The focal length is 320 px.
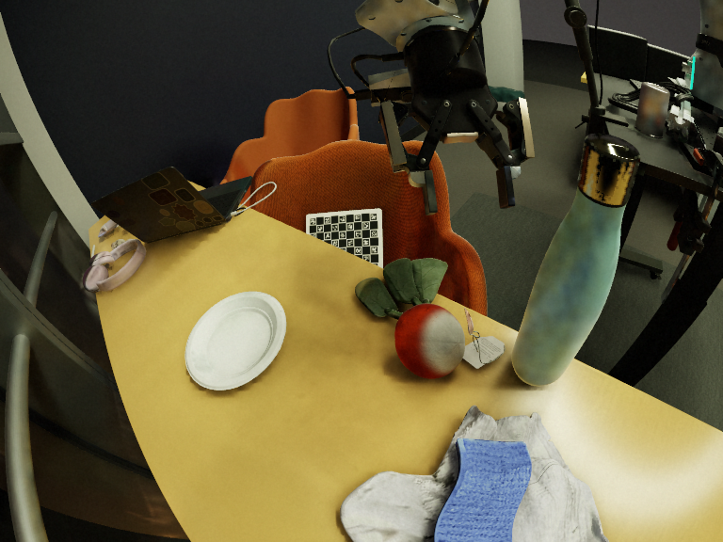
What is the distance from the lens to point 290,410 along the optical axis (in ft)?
1.132

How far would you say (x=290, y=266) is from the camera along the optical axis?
0.529 metres

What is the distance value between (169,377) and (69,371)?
24.9cm

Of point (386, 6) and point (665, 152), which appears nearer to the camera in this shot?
point (386, 6)

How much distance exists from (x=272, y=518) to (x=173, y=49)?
5.469 ft

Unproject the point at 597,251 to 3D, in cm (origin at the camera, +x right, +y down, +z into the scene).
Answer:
(15.4, -1.3, 16.7)

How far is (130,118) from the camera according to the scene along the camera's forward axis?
1018mm

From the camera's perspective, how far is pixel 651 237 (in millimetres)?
1262

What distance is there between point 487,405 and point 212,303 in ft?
1.488

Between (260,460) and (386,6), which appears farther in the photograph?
(260,460)

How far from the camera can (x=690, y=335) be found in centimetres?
84.0

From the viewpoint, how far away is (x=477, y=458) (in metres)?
0.229

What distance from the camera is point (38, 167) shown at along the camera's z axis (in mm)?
756

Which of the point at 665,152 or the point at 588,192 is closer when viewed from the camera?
the point at 588,192

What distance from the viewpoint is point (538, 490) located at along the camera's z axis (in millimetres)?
208

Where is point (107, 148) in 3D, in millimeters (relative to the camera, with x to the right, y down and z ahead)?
(-1106, -536, 993)

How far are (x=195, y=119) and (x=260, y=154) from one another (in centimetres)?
38.6
